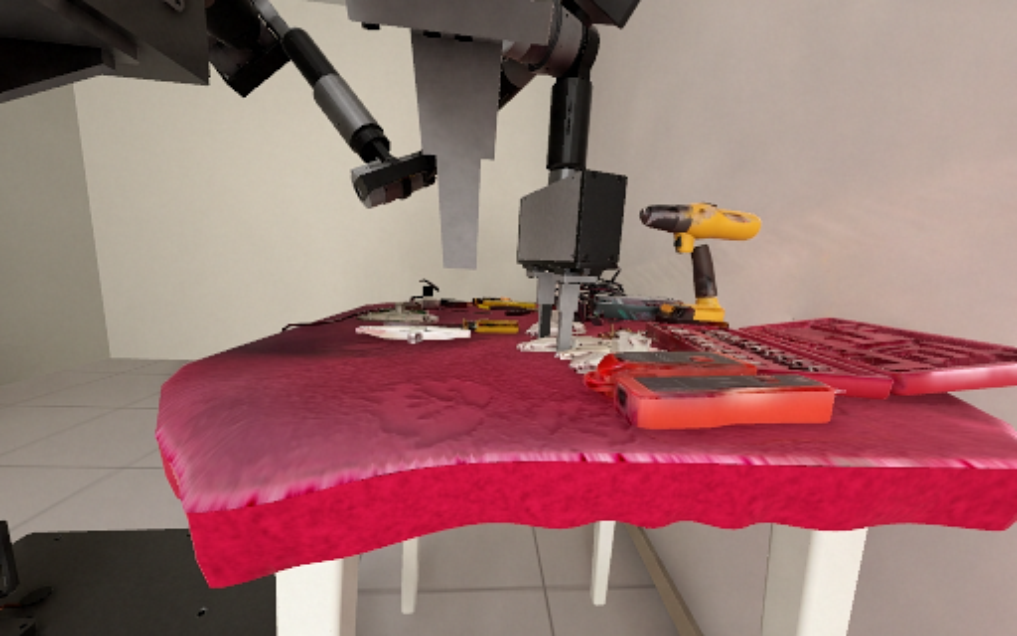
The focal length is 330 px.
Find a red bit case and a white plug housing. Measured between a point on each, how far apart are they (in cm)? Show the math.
Red bit case: at (863, 344), depth ≈ 35.8 cm
White plug housing: at (422, 332), depth ≈ 37.5 cm
Gap in the image plane ≈ 48.0 cm
Depth gap = 37.5 − 35.8 = 1.7 cm
Total distance = √(gap in the image plane² + depth gap²) = √(48.0² + 1.7²) = 48.0 cm
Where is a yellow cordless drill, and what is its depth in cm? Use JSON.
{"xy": [698, 223], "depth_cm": 51.0}
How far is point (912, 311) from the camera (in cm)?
41.4
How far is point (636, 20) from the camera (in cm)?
132.3
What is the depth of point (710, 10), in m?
0.851
